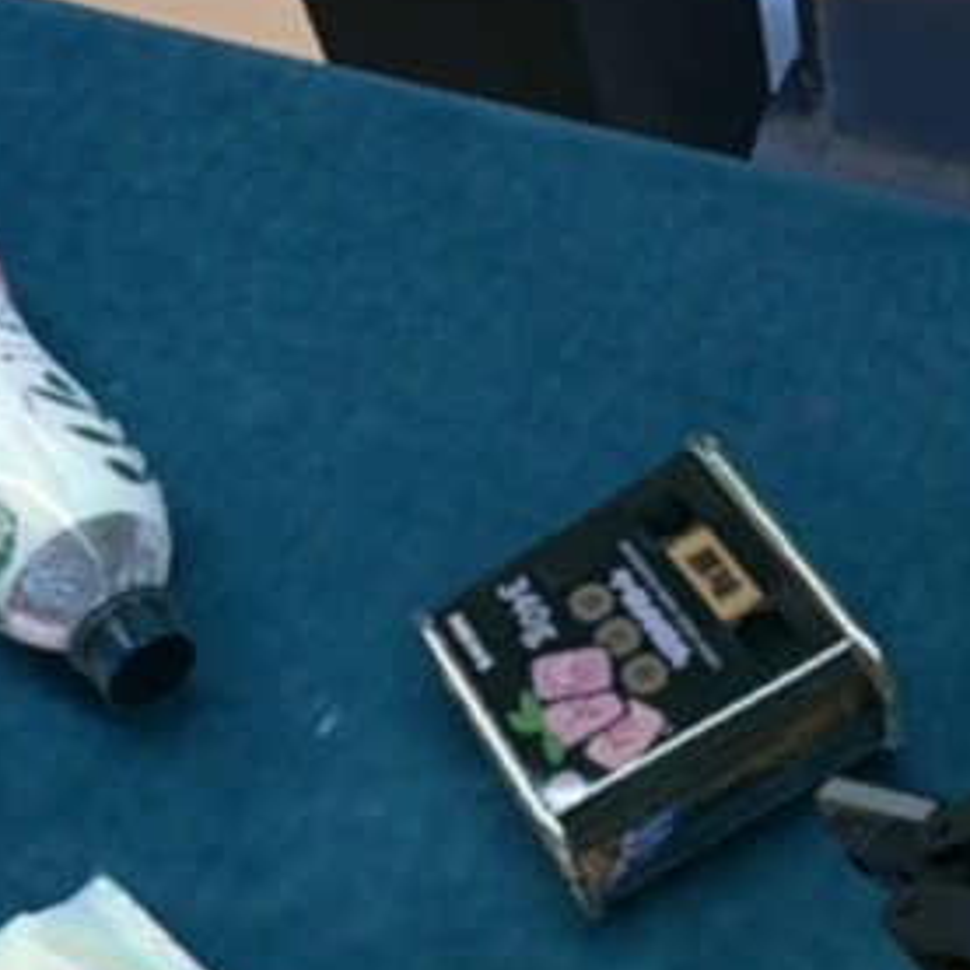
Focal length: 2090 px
To grasp the black tin at pixel 695,674, what opening width is needed?
about 9.5 centimetres
What's the distance from my viewpoint to the black tin at pixel 695,674?
about 52.9 centimetres
How far is the plastic bottle at pixel 1,411 from me, looking through this camera?
about 61.3 centimetres
Estimate how far the plastic bottle at pixel 1,411 lies from the black tin at pixel 695,674 in the physical scene.
about 21.9 centimetres
